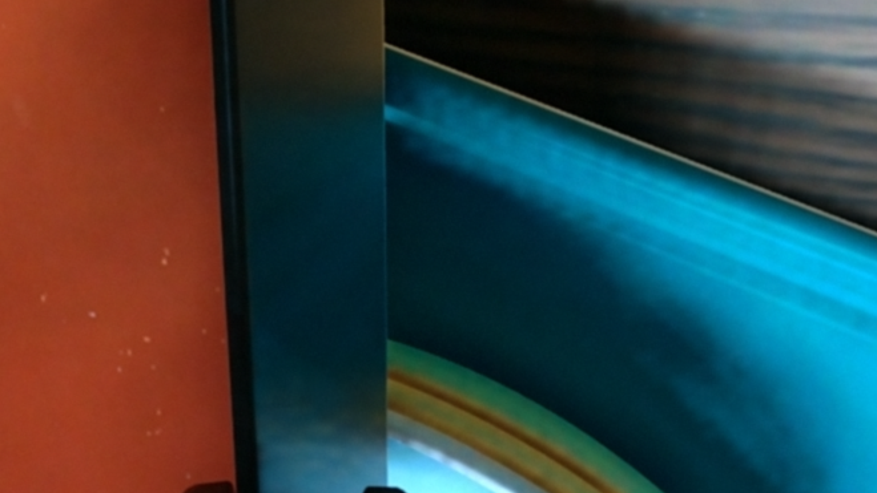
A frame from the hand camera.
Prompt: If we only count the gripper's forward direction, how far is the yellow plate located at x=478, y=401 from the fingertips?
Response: 0.051 meters

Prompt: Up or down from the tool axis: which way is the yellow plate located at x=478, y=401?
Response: down

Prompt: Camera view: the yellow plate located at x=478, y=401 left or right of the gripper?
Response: right

